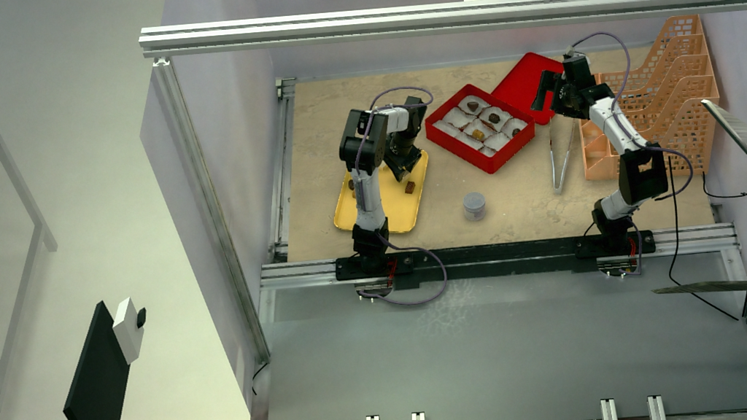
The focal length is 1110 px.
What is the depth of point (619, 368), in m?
2.57
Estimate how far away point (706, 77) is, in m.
2.80
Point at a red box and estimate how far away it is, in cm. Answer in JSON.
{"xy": [467, 154], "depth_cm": 305.2}
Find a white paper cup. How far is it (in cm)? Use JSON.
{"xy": [456, 116], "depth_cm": 319.8}
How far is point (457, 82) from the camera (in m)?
3.30
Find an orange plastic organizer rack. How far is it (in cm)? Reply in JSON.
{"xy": [699, 83], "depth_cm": 281.2}
